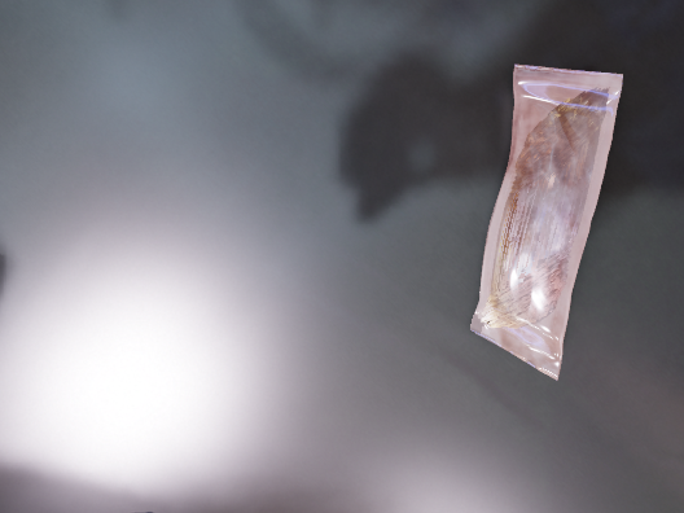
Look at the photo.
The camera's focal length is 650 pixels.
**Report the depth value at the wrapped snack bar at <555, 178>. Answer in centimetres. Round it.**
It's 28 centimetres away.

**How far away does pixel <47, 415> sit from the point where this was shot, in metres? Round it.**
About 0.31 metres.

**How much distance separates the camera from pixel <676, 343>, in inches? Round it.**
Its depth is about 12 inches.

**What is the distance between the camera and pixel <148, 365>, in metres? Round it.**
Somewhere near 0.31 metres.

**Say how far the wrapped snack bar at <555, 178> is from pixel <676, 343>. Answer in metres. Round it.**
approx 0.10 metres

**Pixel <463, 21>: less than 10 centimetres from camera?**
no

